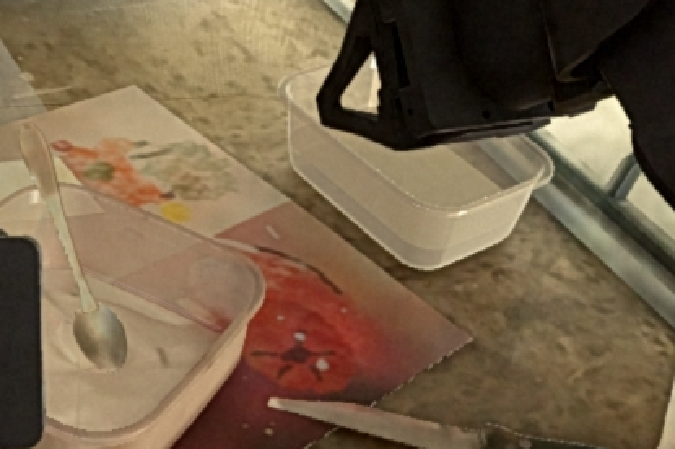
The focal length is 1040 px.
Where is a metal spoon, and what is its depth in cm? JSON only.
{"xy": [95, 344], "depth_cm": 49.0}
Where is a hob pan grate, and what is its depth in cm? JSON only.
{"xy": [651, 236], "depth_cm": 60.4}
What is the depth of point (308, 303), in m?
0.545
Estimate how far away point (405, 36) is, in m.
0.391
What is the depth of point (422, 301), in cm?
56.1
